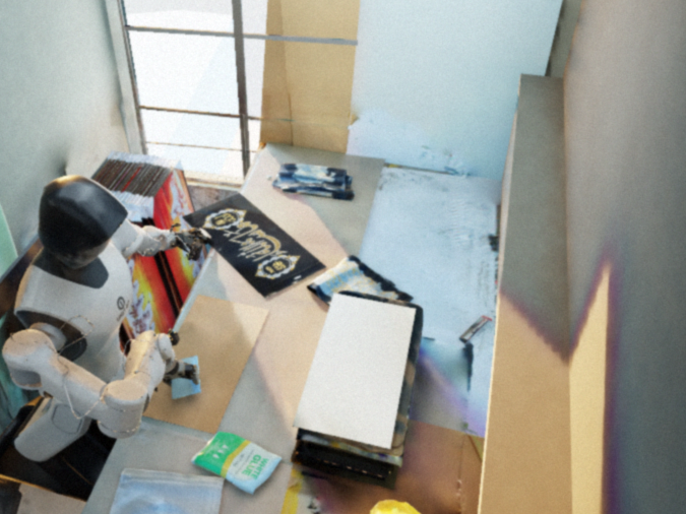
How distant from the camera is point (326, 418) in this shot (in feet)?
6.426

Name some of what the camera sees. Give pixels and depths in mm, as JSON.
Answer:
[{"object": "flat ornamental rectangle", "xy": [239, 240], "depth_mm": 2751}, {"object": "flat board", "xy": [359, 408], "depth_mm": 1990}]

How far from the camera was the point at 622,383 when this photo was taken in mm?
1215

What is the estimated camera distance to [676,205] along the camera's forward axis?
1091 millimetres

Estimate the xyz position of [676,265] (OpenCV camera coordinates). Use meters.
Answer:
(0.468, 0.012, 1.042)

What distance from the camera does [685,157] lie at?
1087 mm

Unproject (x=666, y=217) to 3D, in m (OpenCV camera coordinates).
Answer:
(0.494, -0.061, 1.131)

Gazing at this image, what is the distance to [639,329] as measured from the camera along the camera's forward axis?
116.9 centimetres

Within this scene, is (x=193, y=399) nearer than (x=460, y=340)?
Yes

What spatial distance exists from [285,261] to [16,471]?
4.225 ft

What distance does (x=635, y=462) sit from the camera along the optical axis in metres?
1.071

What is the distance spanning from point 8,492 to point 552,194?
2.072 metres

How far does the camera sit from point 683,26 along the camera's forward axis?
1223 millimetres

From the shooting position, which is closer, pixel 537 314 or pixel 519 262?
pixel 537 314

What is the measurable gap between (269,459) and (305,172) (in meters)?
1.440

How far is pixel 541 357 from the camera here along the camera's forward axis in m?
1.711

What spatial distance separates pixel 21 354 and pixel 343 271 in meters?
1.256
